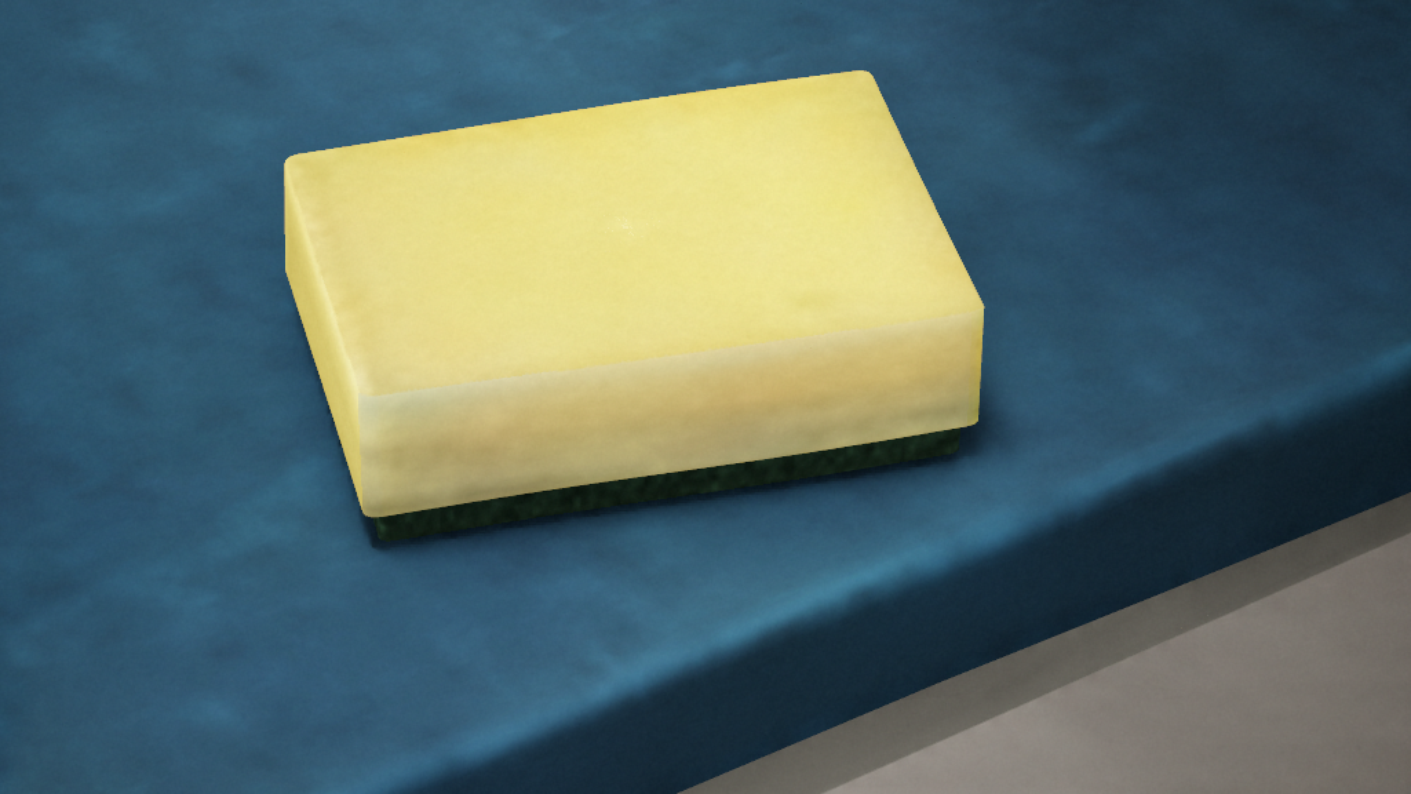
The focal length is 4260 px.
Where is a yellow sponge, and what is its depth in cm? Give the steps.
Pixel: (823, 316)
Endpoints: (311, 352), (957, 253)
Apparent size = sqrt((957 - 311)^2 + (352 - 253)^2) = 654 px
True size ≈ 10.2 cm
Distance = focal length * true size / apparent size = 4260 * 10.2 / 654 = 66.4 cm
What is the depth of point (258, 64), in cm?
75.5
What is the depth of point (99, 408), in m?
0.678
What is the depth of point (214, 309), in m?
0.698
